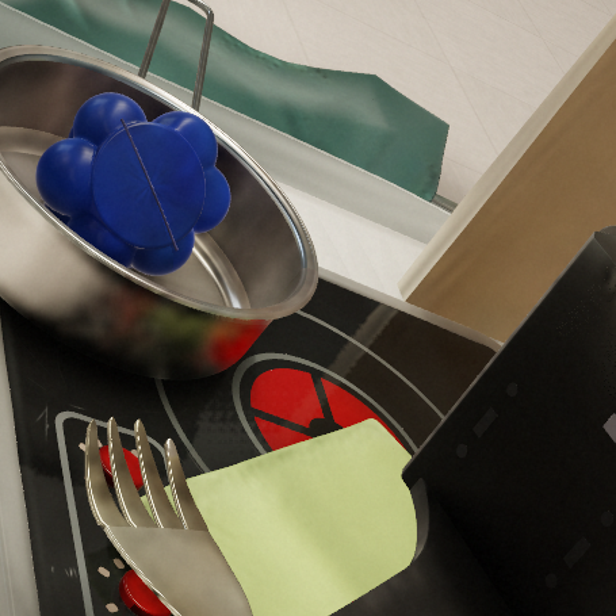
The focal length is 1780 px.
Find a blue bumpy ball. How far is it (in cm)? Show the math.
Position in the image: (164, 202)
Edge pixels: (73, 123), (207, 231)
Size in the image = sqrt((207 - 73)**2 + (231 - 123)**2) = 172 px
Physical size ~ 4.2 cm
Distance from the camera = focal length * physical size / size in the image = 1780 * 4.2 / 172 = 43.5 cm
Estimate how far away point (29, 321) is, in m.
0.41
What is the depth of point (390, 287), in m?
0.54
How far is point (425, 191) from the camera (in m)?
1.82
